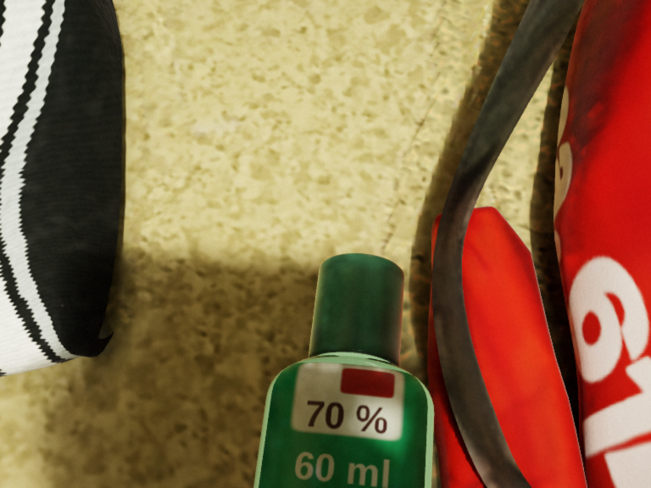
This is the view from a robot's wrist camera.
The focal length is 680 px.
Prompt: If you measured straight from the spot at (370, 240) to the spot at (282, 184) with a ruler, what would you get, in millimetres? Number only.
Response: 38

Prompt: checking depth order, the spot at (419, 462) or the spot at (370, 240) nearer the camera?
Response: spot at (419, 462)

Prompt: need distance the spot at (80, 109) to the spot at (514, 172)
In millimetres, please. Number only.
Response: 154

Prompt: Please identify which of the spot at (489, 403) and the spot at (282, 184) is nearest the camera.
Response: spot at (489, 403)

